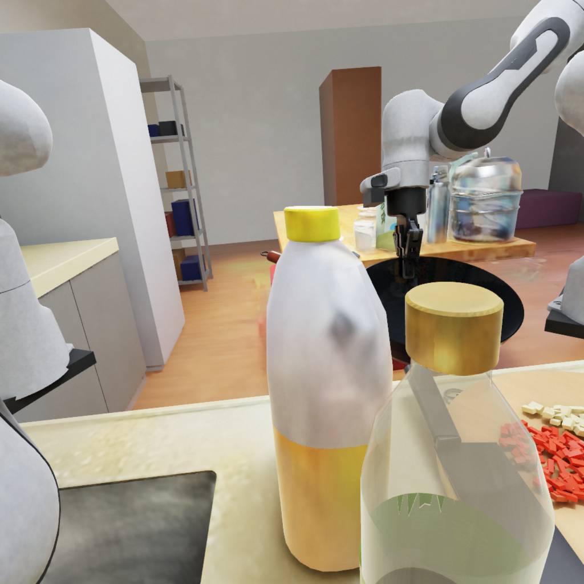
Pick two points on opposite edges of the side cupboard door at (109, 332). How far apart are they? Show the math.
Actual size ≈ 66.9 cm
Opposite edges: (93, 265), (127, 403)
Size in the image = √((127 − 93)² + (403 − 265)²) = 142 px
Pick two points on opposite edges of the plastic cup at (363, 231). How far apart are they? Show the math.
Actual size ≈ 11.6 cm
Opposite edges: (363, 220), (363, 249)
Size in the image = 249 − 220 = 29 px
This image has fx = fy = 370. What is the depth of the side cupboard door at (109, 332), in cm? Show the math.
Depth = focal length × actual size / size in the image = 370 × 66.9 / 142 = 174.3 cm
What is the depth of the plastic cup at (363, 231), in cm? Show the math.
Depth = focal length × actual size / size in the image = 370 × 11.6 / 29 = 148.0 cm
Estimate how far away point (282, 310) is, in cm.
21.8
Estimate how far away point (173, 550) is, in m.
0.39
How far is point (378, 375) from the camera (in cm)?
21.5
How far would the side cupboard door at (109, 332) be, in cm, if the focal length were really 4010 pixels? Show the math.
Depth = focal length × actual size / size in the image = 4010 × 66.9 / 142 = 1889.2 cm
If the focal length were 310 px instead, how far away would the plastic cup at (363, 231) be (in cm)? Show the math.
Depth = focal length × actual size / size in the image = 310 × 11.6 / 29 = 124.0 cm
